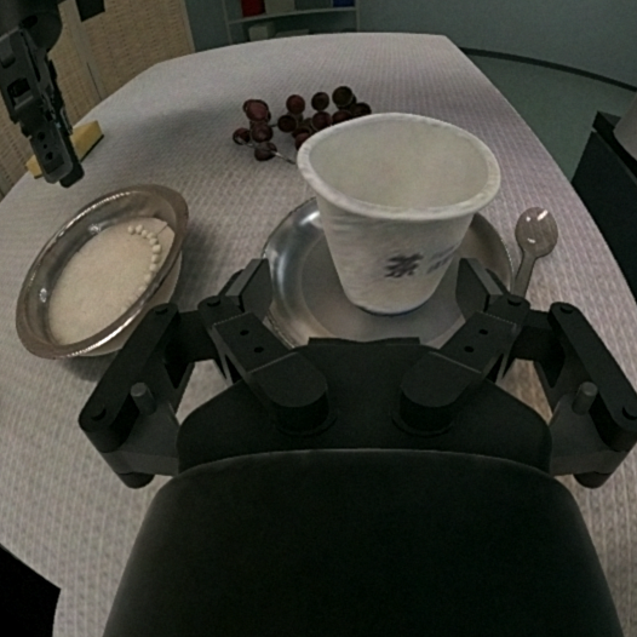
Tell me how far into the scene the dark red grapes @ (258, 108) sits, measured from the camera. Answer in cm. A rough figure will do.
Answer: approx. 25 cm
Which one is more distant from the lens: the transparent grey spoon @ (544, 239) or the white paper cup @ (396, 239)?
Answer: the transparent grey spoon
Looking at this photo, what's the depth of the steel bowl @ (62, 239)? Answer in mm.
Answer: approx. 196 mm
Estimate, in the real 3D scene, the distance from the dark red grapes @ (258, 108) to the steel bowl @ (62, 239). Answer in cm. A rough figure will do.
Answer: approx. 19 cm
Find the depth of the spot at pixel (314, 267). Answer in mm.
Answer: approx. 195 mm
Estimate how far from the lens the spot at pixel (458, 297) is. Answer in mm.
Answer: approx. 142 mm
